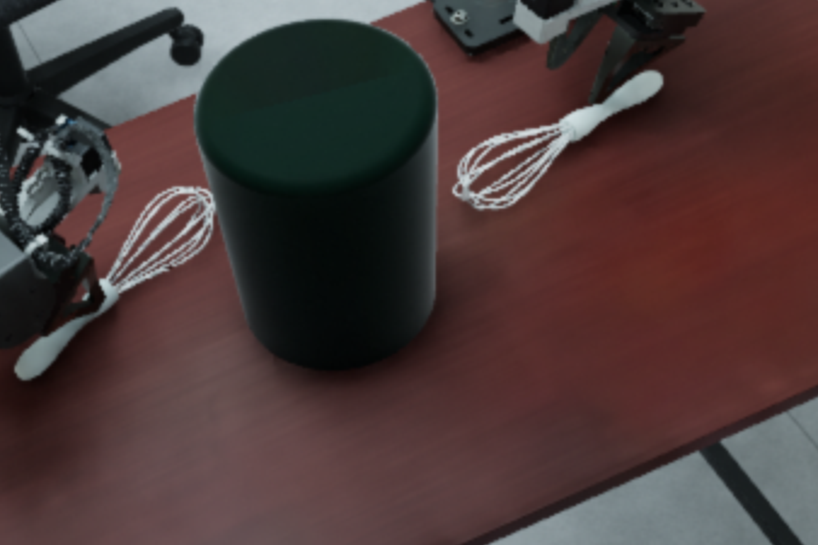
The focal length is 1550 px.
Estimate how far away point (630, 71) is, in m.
1.21
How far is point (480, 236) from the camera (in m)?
1.21
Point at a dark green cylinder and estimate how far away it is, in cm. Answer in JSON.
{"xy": [356, 248], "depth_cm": 103.6}
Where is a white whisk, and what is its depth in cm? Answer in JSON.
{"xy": [30, 359], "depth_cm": 118.5}
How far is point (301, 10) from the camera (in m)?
2.48
